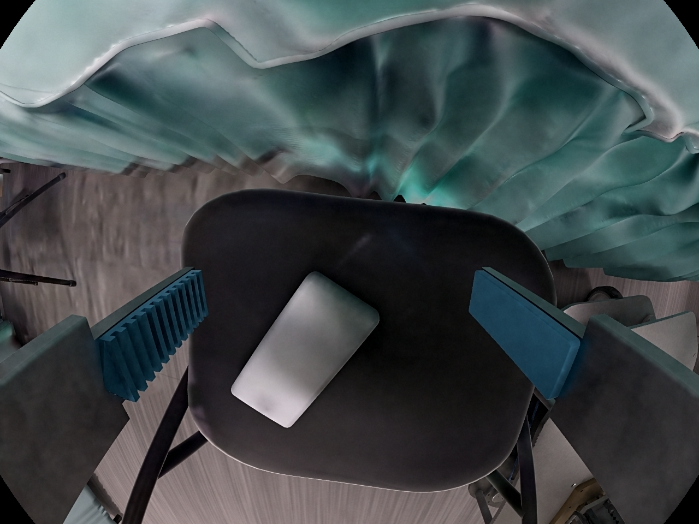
Which is at a greater distance from the camera, point (143,134) or point (88,113)?
Point (143,134)

How much distance separates the camera from point (510,495)? In millimetres, please. Don't use digits.
Two hundred forty-seven millimetres

Distance of point (143,134) relative to point (280,181)? In millimetres, please. Don't use digits.
Three hundred four millimetres

Which is closer to the camera if you compare point (652,176) and point (87,246)?
Point (652,176)

Looking at this photo, what's the depth of point (280,181)? In millimetres, please. Don't use digits.
Five hundred fifty millimetres

So how far away from us is point (435,405) in this picture? In millimetres, please. Don't use digits.
Two hundred fifty-five millimetres

